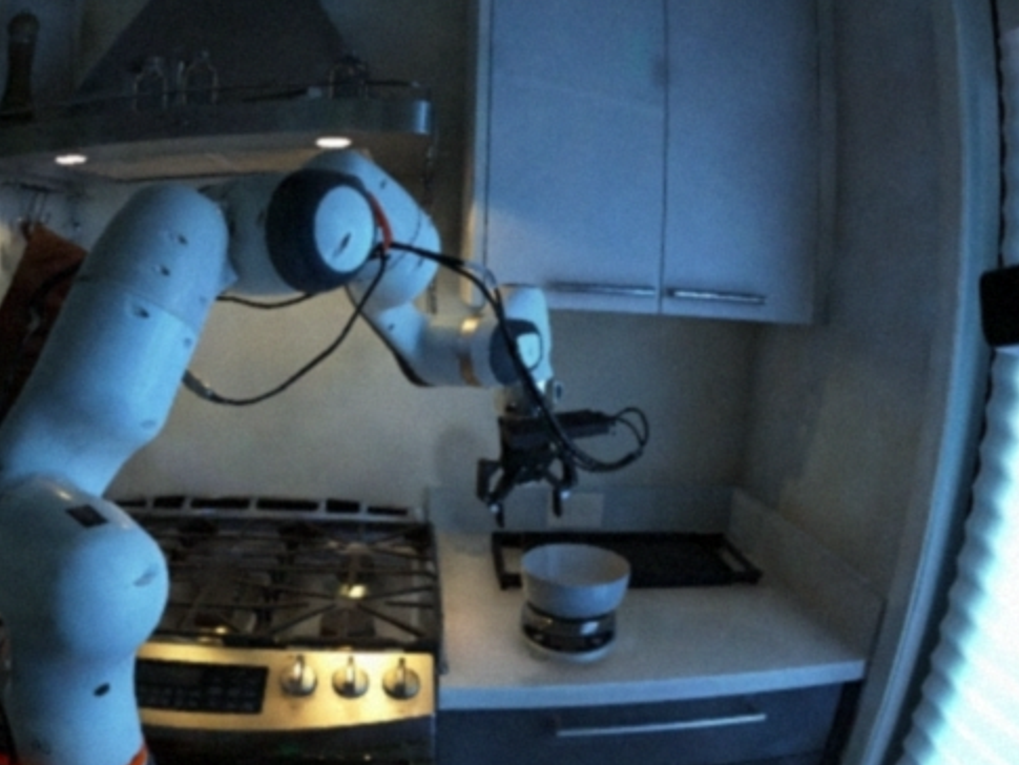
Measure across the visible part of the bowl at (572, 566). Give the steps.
Physical span ≈ 16.3 cm
Edges: (523, 581), (628, 581)
Span in pixels = 628 − 523 = 105 px
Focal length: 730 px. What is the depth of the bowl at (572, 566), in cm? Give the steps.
Depth = focal length × physical span / span in pixels = 730 × 16.3 / 105 = 113.3 cm
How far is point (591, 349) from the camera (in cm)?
153.9
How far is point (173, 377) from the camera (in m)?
0.506
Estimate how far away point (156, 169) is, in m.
1.232
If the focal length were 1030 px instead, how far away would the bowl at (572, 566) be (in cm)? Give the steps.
Depth = focal length × physical span / span in pixels = 1030 × 16.3 / 105 = 159.9 cm
